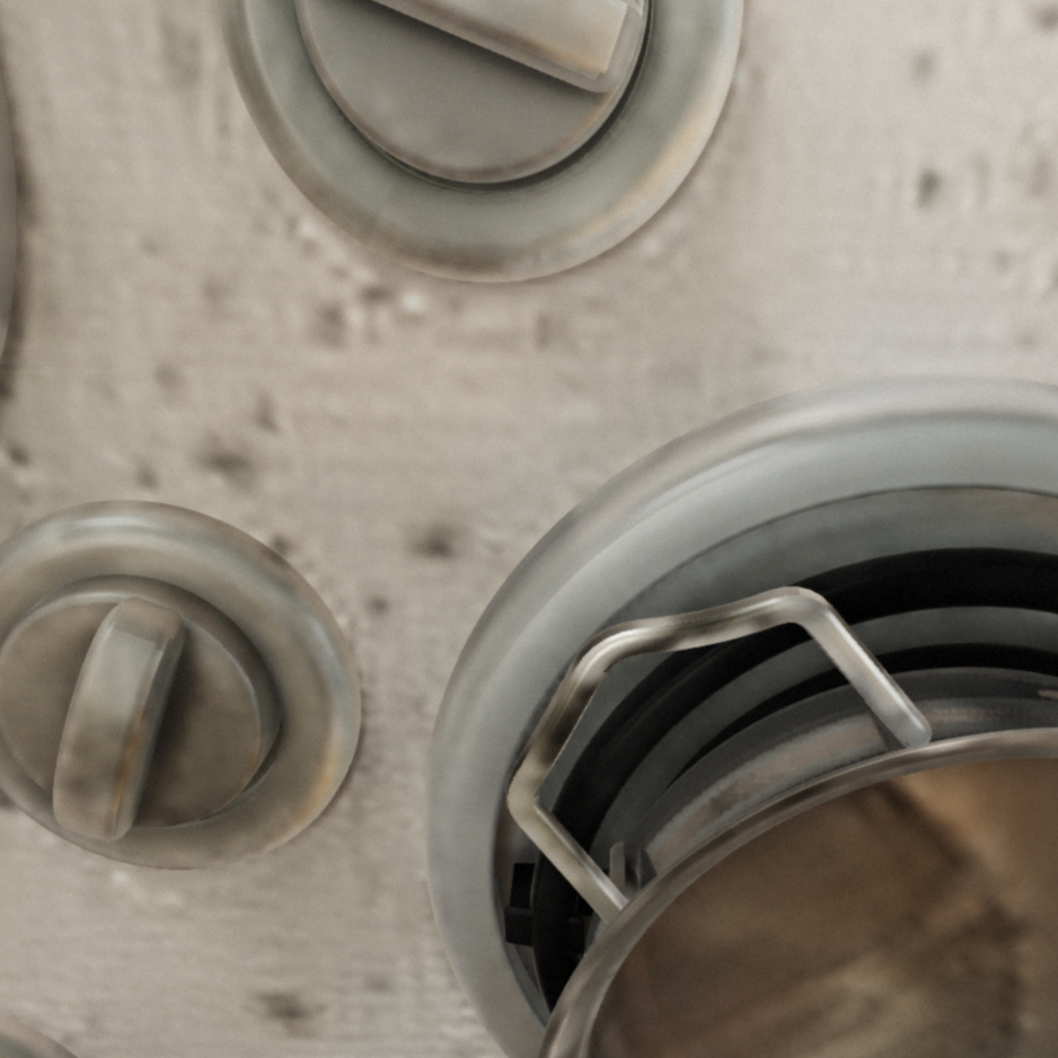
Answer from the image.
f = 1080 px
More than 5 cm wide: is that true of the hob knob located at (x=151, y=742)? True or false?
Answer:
False.
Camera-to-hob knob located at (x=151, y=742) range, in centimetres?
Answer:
13.6 cm.
